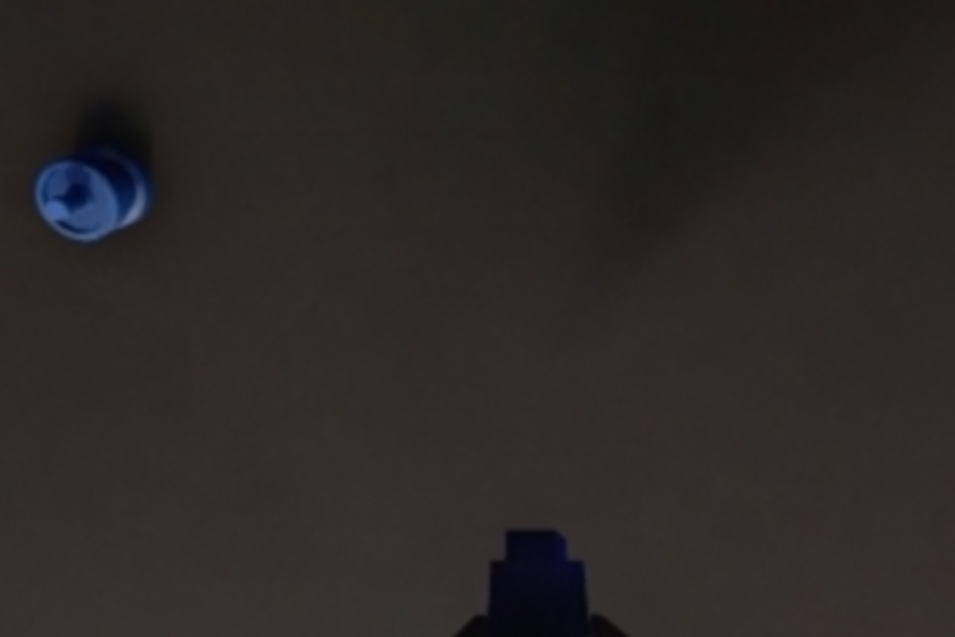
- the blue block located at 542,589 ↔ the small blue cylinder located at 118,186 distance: 99 mm
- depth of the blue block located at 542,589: 100 mm
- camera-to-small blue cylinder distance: 140 mm
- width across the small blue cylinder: 13 mm
